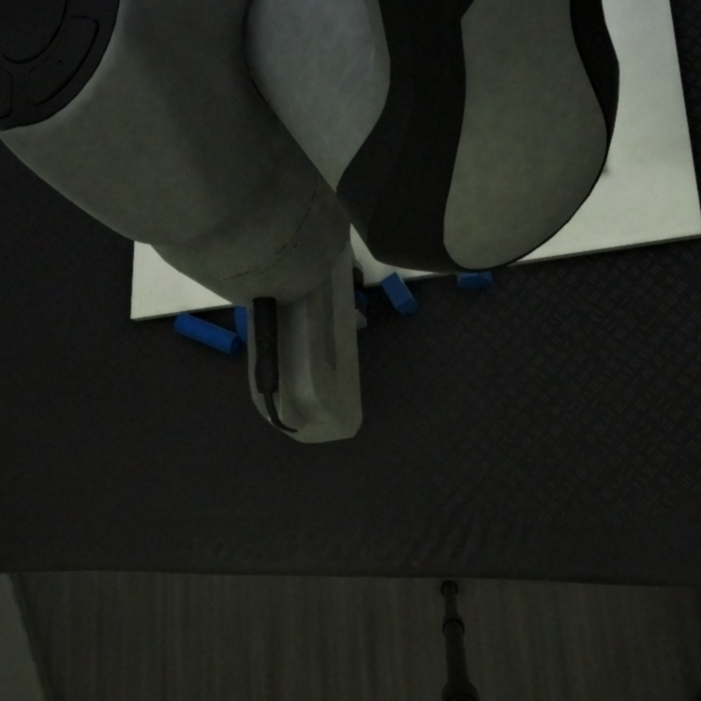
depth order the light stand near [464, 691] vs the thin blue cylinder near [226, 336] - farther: the light stand
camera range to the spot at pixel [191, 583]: 1353 mm
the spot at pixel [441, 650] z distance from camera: 1187 mm
